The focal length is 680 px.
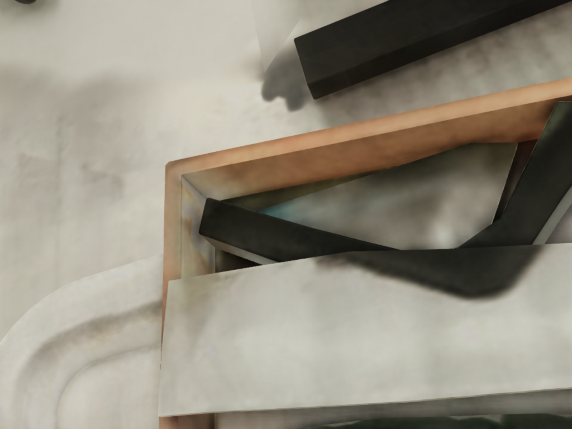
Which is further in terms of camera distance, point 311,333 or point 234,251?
point 234,251

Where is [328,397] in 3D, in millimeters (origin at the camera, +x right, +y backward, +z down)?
(9, -148, 40)

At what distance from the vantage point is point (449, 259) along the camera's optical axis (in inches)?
6.02

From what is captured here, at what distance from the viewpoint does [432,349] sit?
145 millimetres

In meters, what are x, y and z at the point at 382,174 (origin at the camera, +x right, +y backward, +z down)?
(0.027, -0.188, -0.011)

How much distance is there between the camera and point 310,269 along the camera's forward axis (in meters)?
0.163

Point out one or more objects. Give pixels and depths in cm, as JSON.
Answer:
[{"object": "flat whitish strip", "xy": [380, 346], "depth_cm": 14.9}]

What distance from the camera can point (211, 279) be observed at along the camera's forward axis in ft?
0.560

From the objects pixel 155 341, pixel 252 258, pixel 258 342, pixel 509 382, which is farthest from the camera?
pixel 155 341

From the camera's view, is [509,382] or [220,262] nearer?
[509,382]

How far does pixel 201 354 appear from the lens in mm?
162

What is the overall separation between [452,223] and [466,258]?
2.6 centimetres

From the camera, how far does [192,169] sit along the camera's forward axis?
0.191 m

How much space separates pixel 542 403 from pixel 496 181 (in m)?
0.056

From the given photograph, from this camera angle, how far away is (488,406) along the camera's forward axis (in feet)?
0.524

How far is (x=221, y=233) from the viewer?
185 millimetres

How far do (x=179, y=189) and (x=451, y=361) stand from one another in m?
0.089

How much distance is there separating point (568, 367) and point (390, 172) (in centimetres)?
7.3
